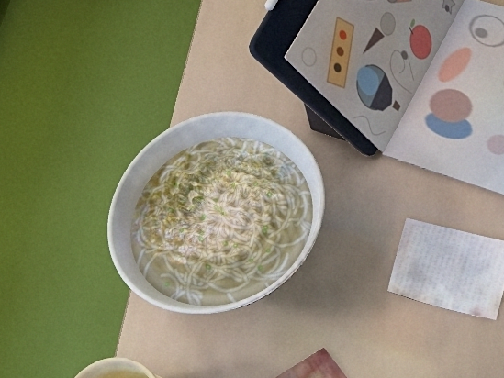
Operator: Ignore everything else; how wide is the white bowl at [248, 174]? Give it in inches.
Robot: 8.0 in
Operator: Along the viewing direction, how far away is the patterned booklet? Give it in inches.
Robot: 29.9 in
Operator: Depth to the white bowl at [248, 174], please. Give it in inches.
Robot: 26.3 in
Operator: What's the distance to the white paper slip at [475, 281] from the camera position? Give it in inches.
Robot: 26.6 in
